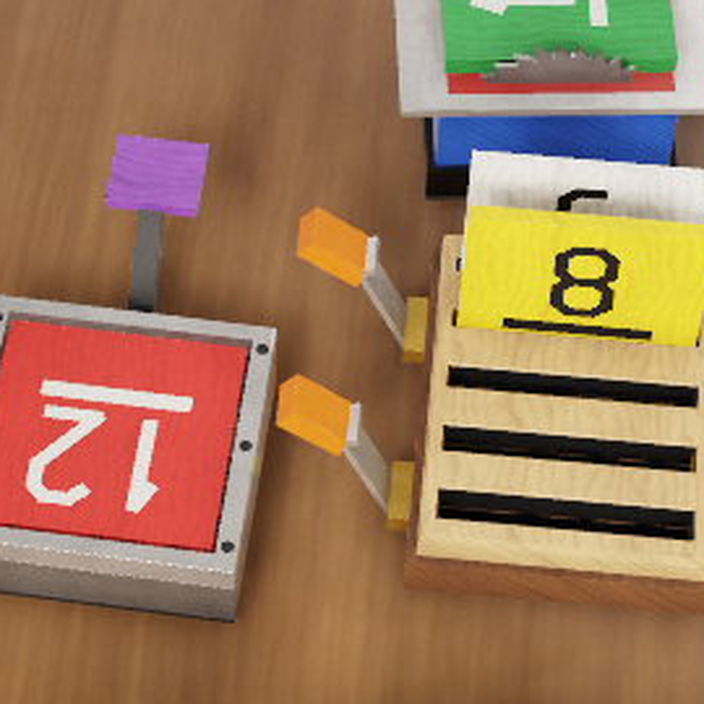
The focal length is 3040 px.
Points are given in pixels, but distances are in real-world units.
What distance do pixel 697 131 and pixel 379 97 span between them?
163mm

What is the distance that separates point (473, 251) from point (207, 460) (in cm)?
15.4

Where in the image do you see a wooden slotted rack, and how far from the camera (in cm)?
(538,449), 141.0 cm

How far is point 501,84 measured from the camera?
147.2 centimetres

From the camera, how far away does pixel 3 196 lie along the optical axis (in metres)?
1.519

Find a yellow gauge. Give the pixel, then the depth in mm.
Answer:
[538,267], 1394 mm

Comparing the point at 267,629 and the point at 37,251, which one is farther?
the point at 37,251

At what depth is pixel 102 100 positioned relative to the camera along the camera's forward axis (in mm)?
1558

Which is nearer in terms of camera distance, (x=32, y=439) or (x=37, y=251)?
(x=32, y=439)

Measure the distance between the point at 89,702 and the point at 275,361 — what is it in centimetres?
19.1

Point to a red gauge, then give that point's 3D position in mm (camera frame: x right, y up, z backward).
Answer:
(152, 436), at (-91, -39, -1386)

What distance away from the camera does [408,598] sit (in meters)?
1.389

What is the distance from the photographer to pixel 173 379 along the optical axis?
1.405 m

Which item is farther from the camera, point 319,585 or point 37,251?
point 37,251

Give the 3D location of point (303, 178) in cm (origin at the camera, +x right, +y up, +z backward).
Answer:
(-2.4, 8.7, -153.2)

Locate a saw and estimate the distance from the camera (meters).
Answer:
(598, 121), 1.487 meters

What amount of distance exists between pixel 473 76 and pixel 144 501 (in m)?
0.274

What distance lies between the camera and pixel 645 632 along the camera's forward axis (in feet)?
4.537

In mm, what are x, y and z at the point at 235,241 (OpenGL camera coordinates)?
(-58, 55, -1507)

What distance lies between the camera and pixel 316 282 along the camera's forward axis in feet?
4.901

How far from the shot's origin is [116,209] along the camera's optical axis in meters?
1.517
